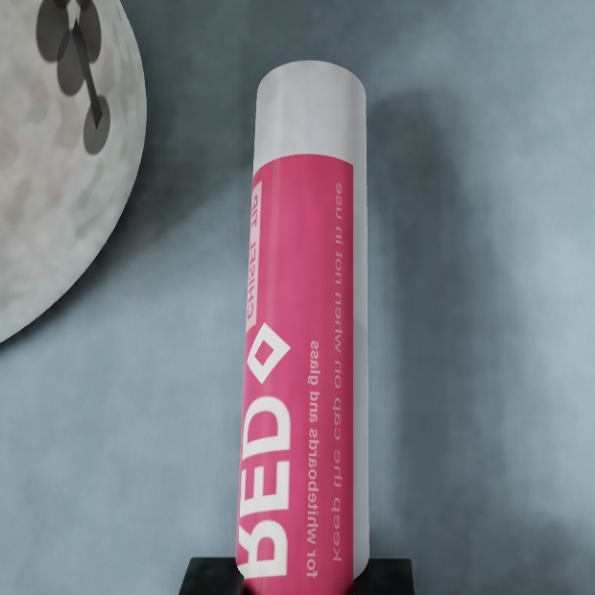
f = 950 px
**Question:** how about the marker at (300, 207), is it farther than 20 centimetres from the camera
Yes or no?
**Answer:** No

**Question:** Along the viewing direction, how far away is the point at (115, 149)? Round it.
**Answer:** Approx. 16 centimetres

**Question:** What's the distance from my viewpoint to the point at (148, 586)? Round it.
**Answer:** Approx. 14 centimetres

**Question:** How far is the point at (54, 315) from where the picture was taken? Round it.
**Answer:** Approx. 16 centimetres

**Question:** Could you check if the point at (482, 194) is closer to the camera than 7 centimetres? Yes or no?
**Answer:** No

